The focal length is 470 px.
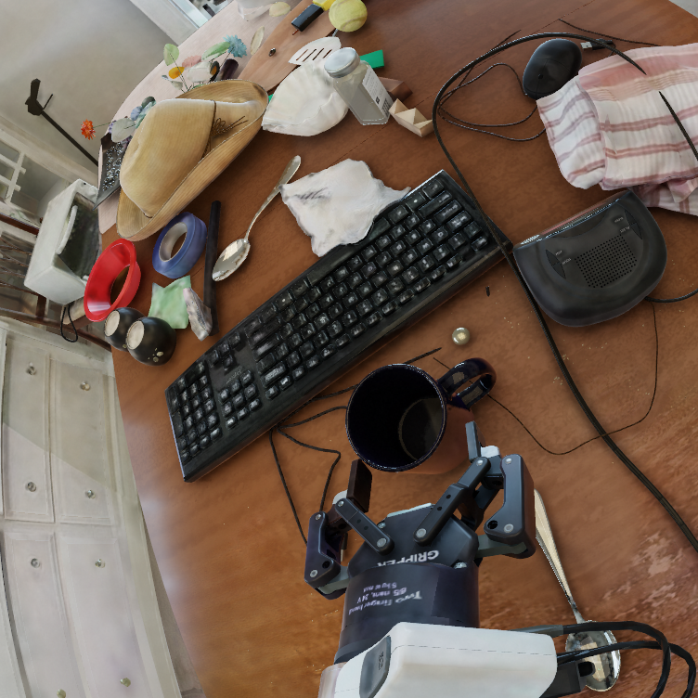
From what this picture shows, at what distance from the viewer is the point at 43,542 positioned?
4.191ft

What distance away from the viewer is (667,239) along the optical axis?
1.198ft

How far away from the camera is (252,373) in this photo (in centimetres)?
52.9

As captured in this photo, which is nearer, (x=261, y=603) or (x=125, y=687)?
(x=261, y=603)

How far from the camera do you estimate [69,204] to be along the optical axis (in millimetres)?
1355

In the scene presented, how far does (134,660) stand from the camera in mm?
1349

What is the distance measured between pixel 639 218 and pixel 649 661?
381 mm

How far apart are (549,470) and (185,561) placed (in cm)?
44.0

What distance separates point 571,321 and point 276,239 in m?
0.381

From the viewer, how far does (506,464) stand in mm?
262

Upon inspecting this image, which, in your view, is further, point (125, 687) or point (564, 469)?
point (125, 687)

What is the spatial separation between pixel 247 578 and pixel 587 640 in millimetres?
356

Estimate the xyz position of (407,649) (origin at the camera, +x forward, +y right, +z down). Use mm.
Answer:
(135, 18, 100)

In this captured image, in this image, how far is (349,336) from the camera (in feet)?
1.559

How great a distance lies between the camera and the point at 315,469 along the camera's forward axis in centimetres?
48.0

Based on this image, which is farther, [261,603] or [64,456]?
[64,456]

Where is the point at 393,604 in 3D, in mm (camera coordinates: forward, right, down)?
(203, 19, 122)

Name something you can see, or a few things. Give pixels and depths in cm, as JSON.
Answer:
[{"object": "black keyboard", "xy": [319, 312], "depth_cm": 50.7}, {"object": "dark blue mug", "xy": [420, 416], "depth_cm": 43.4}, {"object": "red bowl", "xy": [110, 275], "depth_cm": 75.8}, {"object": "black clock radio", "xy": [591, 268], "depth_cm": 34.9}, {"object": "long black cable", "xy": [477, 204], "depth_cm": 43.4}]
